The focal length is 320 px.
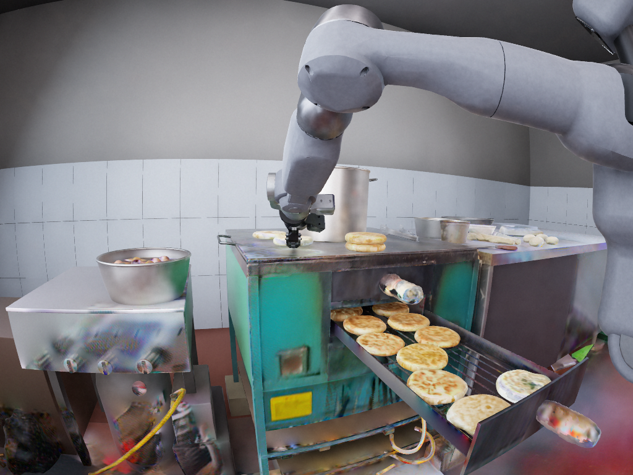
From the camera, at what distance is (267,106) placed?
2417 mm

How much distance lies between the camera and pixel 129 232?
2165 mm

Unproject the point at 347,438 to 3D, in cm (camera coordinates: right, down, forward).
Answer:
(10.0, 65.5, 90.9)

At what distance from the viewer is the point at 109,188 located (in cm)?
207.0

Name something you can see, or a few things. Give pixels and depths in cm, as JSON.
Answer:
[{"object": "golden pie", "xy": [361, 238], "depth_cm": 86.1}, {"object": "metal can", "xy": [447, 231], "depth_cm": 127.3}, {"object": "black oven rack", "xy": [563, 419], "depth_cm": 34.0}]

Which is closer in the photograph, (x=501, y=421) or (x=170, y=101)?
(x=501, y=421)

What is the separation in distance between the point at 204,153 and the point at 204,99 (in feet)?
1.431

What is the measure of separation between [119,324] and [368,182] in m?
0.916

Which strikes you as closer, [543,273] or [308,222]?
[308,222]

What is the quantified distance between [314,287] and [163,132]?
2007 mm

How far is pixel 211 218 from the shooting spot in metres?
2.374

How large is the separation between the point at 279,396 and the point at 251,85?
229.2 cm

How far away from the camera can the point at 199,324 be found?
7.969 feet

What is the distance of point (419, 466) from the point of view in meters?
1.038

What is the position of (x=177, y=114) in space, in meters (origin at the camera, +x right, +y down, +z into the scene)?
(-1.059, -0.936, 2.189)

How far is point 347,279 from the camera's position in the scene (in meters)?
0.841

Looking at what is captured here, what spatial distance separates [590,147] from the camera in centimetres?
24.6

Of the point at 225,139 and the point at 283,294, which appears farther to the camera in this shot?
the point at 225,139
